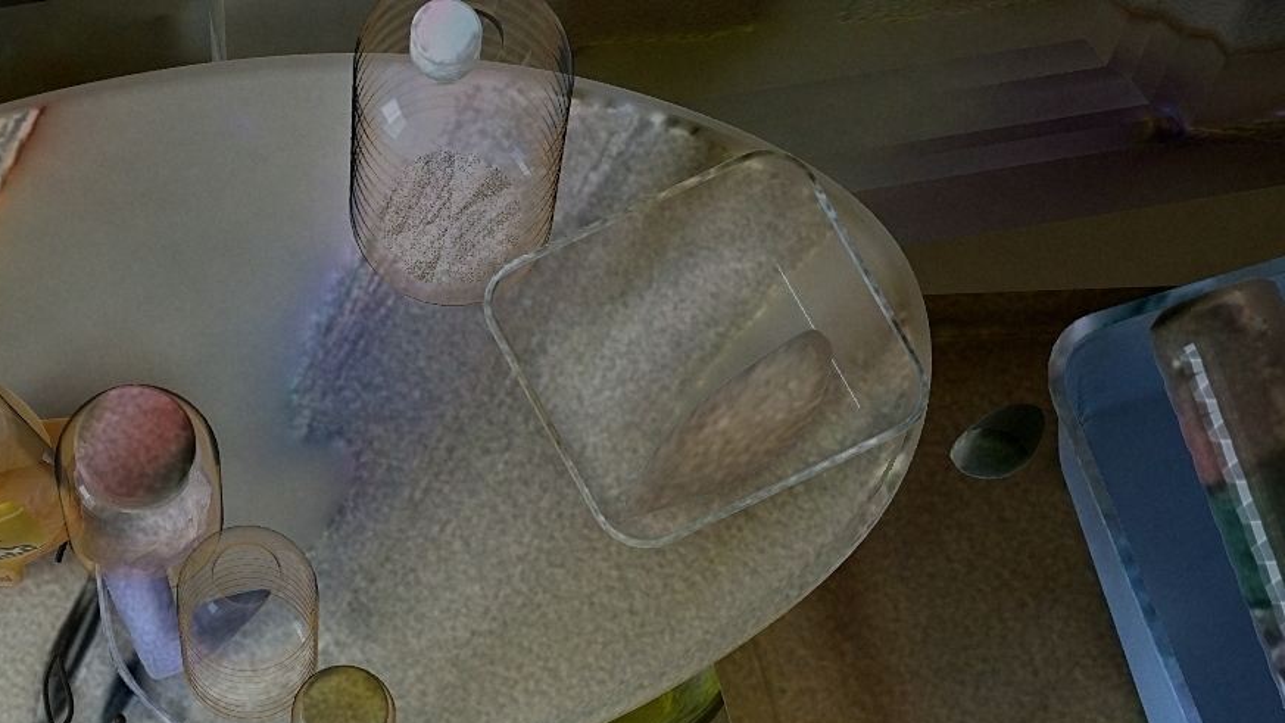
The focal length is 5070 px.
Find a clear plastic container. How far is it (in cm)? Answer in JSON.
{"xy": [689, 420], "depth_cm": 205.3}
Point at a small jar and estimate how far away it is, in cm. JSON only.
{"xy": [354, 711], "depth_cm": 200.9}
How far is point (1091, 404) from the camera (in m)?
2.38
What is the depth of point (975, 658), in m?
2.38
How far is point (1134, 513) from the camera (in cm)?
239.8
